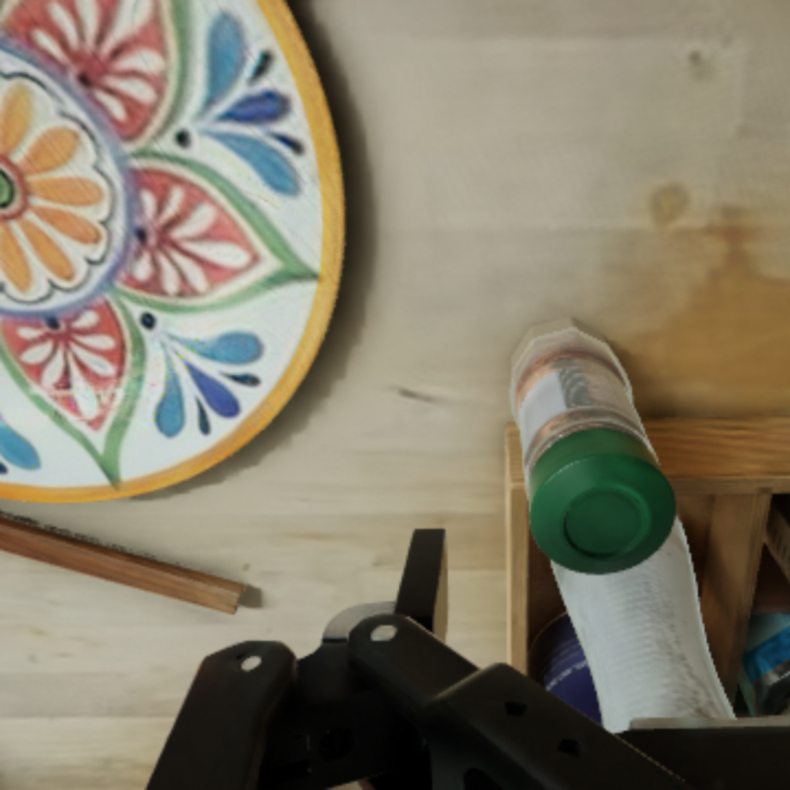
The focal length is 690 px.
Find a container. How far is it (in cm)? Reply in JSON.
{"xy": [582, 382], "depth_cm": 22.7}
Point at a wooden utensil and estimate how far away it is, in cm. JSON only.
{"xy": [227, 595], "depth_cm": 33.1}
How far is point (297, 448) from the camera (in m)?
0.311
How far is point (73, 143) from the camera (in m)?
0.250
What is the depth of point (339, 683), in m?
0.104
